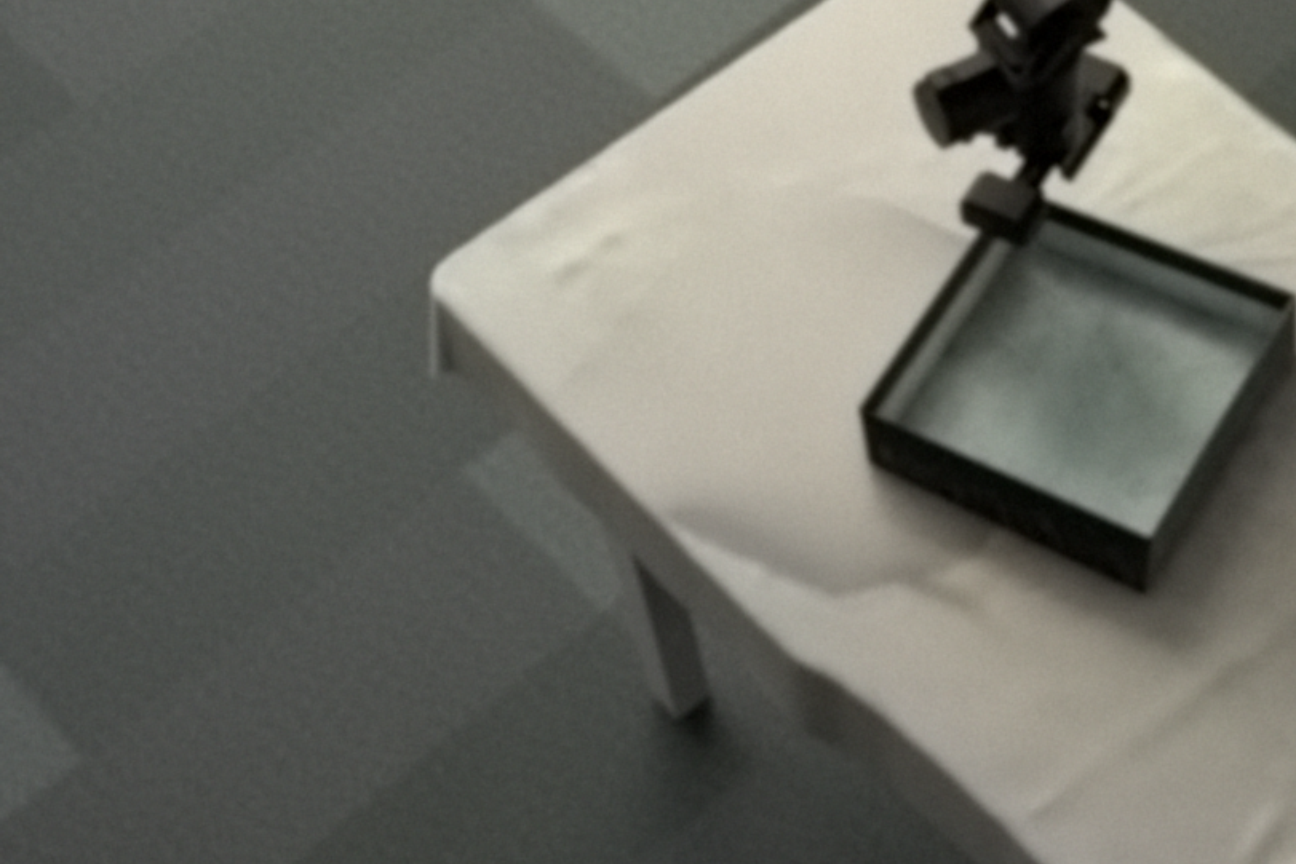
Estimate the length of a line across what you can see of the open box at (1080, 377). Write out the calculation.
Physical size ≈ 27.0 cm
Endpoints: (928, 305), (1233, 451)
Size in pixels = √((1233 − 928)² + (451 − 305)²) = 338 px
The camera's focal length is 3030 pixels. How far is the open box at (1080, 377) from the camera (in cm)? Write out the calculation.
Depth = focal length × physical size ÷ size in pixels = 3030 × 27.0 ÷ 338 = 242.0 cm
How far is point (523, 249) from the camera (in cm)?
254.8
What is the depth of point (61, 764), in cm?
308.7
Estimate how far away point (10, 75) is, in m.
3.67
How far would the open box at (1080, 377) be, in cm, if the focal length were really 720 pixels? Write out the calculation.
Depth = focal length × physical size ÷ size in pixels = 720 × 27.0 ÷ 338 = 57.5 cm
